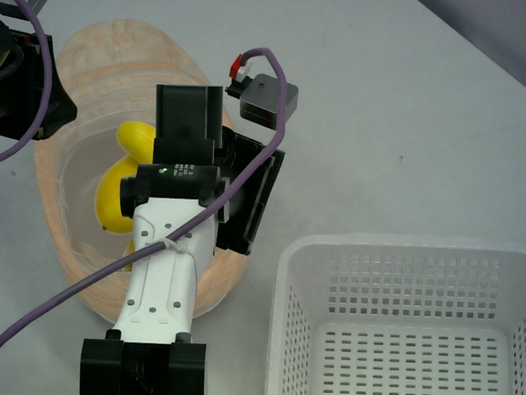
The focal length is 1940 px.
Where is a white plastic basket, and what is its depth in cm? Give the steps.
Pixel: (303, 254)
Edge pixels: (395, 234), (395, 392)
Apparent size = 392 - 234 = 158 px
Actual size ≈ 15.5 cm
Distance from the camera = focal length × actual size / apparent size = 1940 × 15.5 / 158 = 190.3 cm
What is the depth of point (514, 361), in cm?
188.4
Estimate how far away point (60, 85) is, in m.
1.866
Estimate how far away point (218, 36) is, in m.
2.174
